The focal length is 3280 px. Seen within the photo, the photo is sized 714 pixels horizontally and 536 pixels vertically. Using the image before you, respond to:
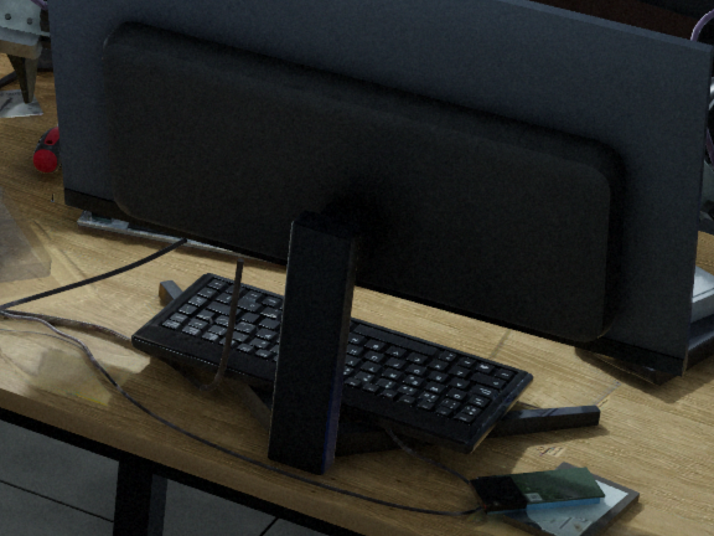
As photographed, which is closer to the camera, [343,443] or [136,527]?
[343,443]

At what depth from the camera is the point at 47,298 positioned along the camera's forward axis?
9.171 feet

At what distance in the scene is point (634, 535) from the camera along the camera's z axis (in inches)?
101.28

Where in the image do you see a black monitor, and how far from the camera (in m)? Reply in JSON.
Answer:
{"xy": [490, 185], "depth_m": 2.490}

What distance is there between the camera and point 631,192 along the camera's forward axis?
2479 millimetres

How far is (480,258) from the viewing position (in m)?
2.545

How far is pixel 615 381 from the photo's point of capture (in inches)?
109.18

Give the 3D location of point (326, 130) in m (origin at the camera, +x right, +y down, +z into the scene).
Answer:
(-0.023, -0.105, 2.522)

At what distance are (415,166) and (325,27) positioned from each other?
0.127 m

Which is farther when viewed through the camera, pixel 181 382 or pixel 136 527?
pixel 136 527

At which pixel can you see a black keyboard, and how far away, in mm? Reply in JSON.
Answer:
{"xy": [460, 387], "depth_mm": 2676}

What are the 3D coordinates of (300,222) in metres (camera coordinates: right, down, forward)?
(-0.043, -0.035, 2.508)

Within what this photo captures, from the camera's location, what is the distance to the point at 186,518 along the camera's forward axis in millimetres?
3865

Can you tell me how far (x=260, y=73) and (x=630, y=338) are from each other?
0.357 meters

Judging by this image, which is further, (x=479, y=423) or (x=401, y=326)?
(x=401, y=326)

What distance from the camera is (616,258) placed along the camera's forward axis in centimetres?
251.1

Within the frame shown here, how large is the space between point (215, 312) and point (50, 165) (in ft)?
0.996

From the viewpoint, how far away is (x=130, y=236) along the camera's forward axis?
2894mm

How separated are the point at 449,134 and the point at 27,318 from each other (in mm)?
457
